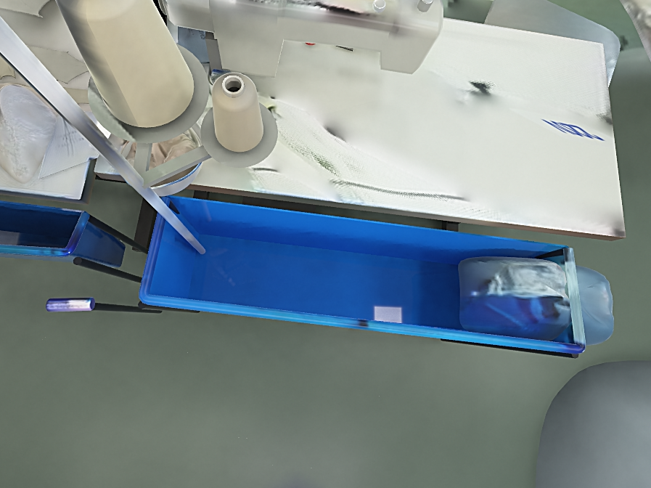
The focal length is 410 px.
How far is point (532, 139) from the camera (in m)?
1.023
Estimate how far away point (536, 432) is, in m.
1.585
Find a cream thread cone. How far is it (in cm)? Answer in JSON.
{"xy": [240, 103], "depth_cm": 50.9}
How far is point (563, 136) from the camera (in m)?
1.034
